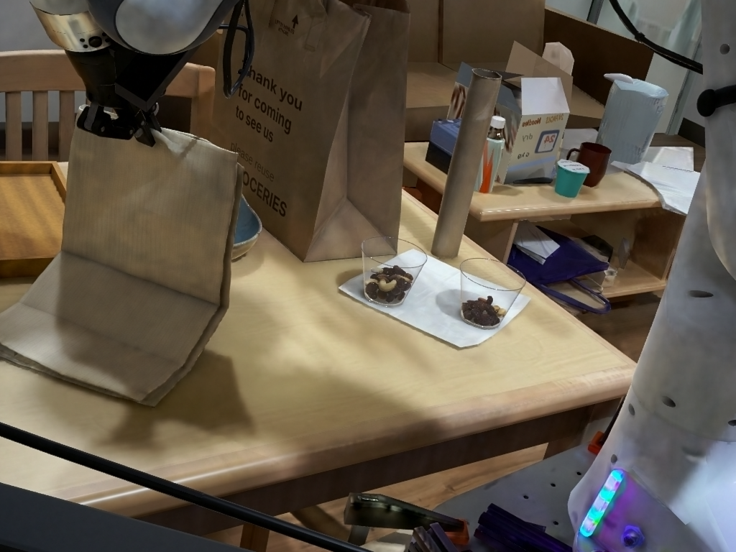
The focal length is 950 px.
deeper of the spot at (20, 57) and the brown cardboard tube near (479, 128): the spot at (20, 57)
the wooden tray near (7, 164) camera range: 1.37 m
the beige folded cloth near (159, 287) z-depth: 1.10 m
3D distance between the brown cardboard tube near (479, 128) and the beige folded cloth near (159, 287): 0.51 m
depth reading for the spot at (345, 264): 1.35 m
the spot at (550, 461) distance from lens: 0.98 m
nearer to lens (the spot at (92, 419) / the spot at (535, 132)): the spot at (92, 419)
